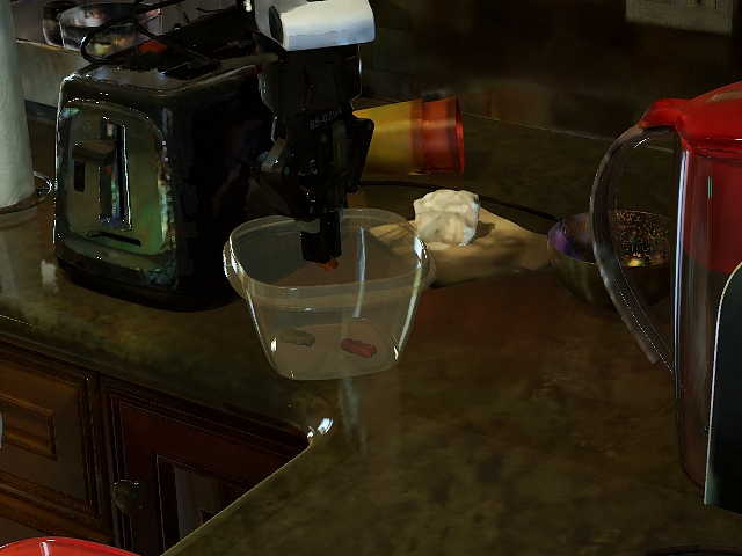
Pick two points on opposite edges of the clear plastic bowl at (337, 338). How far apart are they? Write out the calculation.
Actual span ≈ 13.8 cm
Edges: (246, 303), (431, 284)
Apparent span = √((431 − 246)² + (303 − 284)²) = 186 px
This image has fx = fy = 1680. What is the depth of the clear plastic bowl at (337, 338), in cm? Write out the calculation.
Distance from the camera = focal length × actual span / apparent span = 1680 × 13.8 / 186 = 124.6 cm
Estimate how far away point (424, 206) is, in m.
1.536
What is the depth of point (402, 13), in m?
1.856
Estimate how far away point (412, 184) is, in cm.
165.4
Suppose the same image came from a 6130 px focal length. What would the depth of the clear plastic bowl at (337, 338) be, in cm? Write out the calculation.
Distance from the camera = focal length × actual span / apparent span = 6130 × 13.8 / 186 = 454.8 cm
